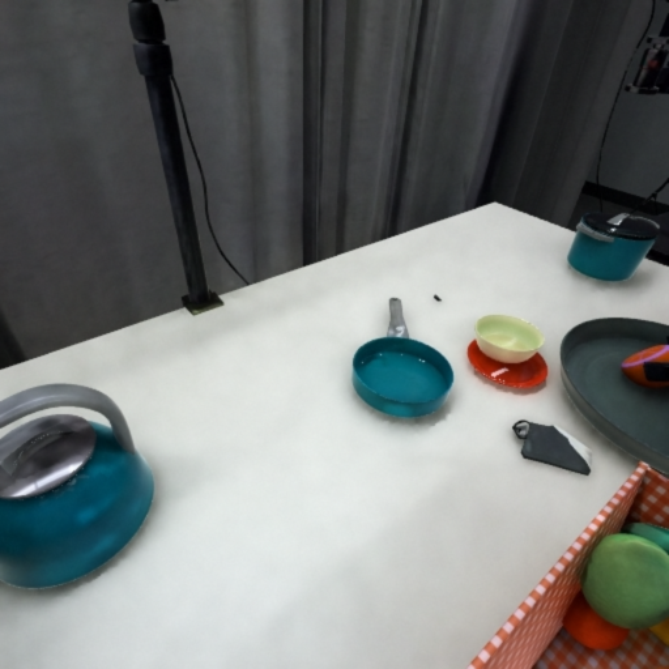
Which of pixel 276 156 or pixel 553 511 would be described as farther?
pixel 276 156

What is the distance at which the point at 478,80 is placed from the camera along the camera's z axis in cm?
149.3

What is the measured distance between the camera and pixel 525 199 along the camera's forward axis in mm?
2196

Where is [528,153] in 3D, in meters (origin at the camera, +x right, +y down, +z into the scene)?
(0.942, -0.879, 2.015)

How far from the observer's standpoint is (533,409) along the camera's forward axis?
0.467 metres

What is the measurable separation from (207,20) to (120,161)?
35.1 centimetres

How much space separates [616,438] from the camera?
16.34 inches

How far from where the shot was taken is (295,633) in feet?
0.950

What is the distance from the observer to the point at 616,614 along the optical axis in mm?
240

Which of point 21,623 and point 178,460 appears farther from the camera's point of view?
point 178,460

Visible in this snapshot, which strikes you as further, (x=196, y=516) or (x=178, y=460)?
(x=178, y=460)

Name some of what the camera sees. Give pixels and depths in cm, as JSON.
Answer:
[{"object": "small teal frying pan", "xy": [391, 379], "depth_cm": 48.6}, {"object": "teal kettle", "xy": [67, 549], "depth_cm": 29.1}, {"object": "teal pot", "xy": [612, 256], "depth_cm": 67.1}, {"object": "green toy fruit", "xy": [622, 572], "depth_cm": 23.9}]

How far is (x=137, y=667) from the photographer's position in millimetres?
270

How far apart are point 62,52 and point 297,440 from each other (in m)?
0.850

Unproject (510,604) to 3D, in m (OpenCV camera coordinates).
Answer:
(0.132, 0.202, 0.311)

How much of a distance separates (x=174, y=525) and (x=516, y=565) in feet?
0.920

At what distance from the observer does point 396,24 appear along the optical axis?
3.782ft

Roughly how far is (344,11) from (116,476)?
1179mm
